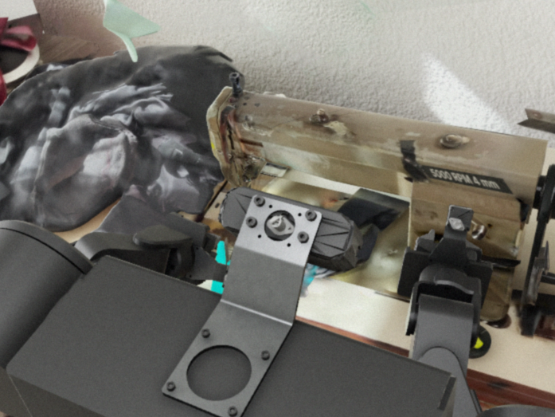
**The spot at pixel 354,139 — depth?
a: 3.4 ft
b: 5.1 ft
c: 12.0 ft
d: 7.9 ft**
a

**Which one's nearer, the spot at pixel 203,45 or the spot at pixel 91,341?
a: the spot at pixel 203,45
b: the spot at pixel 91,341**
b

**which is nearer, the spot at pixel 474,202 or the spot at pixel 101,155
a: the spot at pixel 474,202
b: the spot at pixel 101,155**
a

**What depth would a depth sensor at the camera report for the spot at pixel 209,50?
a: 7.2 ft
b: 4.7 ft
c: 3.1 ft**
b

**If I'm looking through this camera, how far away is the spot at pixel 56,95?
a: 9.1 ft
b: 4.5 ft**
b

